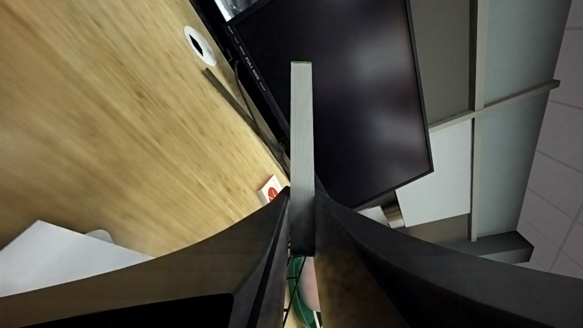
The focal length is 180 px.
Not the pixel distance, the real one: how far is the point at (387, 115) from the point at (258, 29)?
roughly 17.4 in
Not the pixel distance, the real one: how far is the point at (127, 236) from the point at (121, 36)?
roughly 10.5 in
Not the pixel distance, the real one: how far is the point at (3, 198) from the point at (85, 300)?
roughly 8.5 in
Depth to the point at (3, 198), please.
roughly 4.9 in
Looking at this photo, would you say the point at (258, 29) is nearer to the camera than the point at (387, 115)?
yep
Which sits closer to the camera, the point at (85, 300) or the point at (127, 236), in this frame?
the point at (85, 300)
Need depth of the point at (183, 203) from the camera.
roughly 9.6 in
